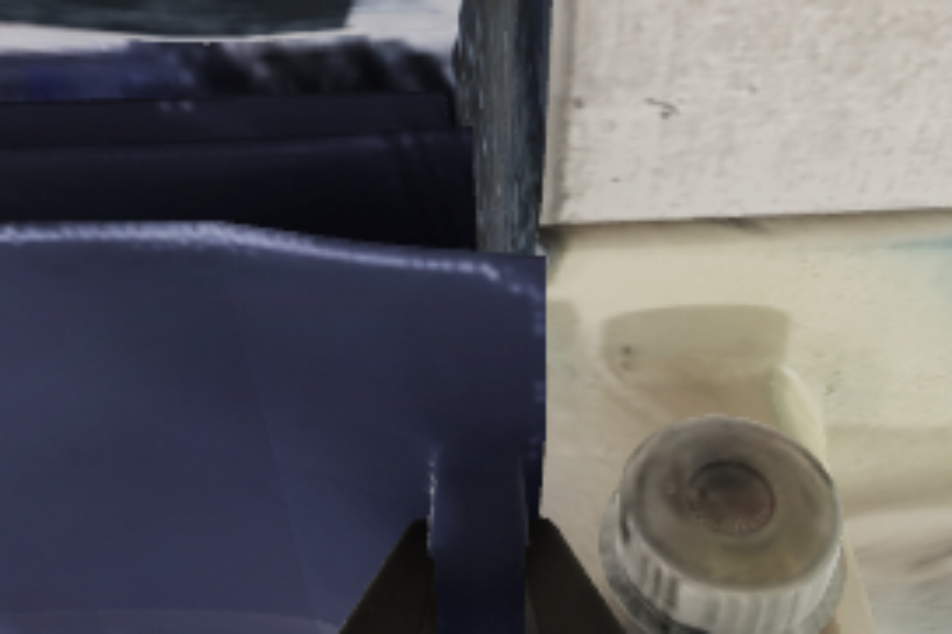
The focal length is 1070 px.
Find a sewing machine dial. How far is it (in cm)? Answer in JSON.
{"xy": [747, 583], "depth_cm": 17.4}
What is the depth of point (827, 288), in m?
0.22
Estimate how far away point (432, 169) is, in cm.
9.3
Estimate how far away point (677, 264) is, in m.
0.22
